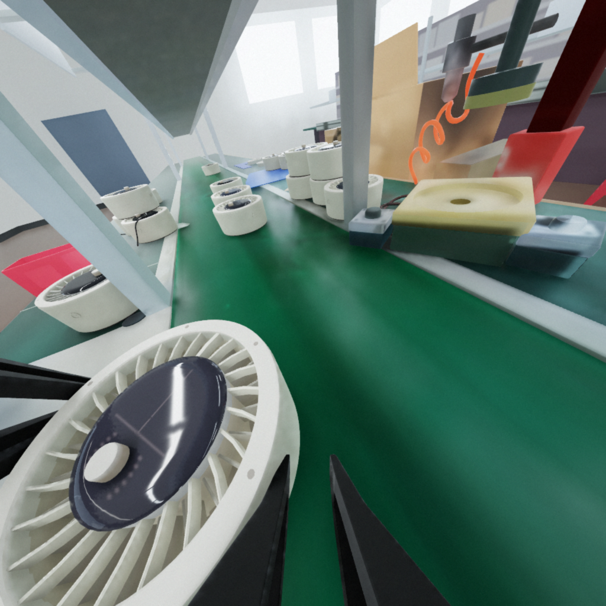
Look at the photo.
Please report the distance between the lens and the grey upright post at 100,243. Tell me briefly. The estimated depth of the grey upright post at 100,243 from the camera is 262 millimeters.
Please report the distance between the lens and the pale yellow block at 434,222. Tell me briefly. The estimated depth of the pale yellow block at 434,222 from the camera is 298 millimeters.
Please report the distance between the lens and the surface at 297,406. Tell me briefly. The estimated depth of the surface at 297,406 from the camera is 195 millimeters.
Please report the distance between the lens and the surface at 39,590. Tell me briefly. The estimated depth of the surface at 39,590 from the camera is 71 millimeters.
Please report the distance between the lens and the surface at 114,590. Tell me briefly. The estimated depth of the surface at 114,590 from the camera is 69 millimeters.
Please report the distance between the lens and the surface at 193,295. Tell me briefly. The estimated depth of the surface at 193,295 from the camera is 374 millimeters.
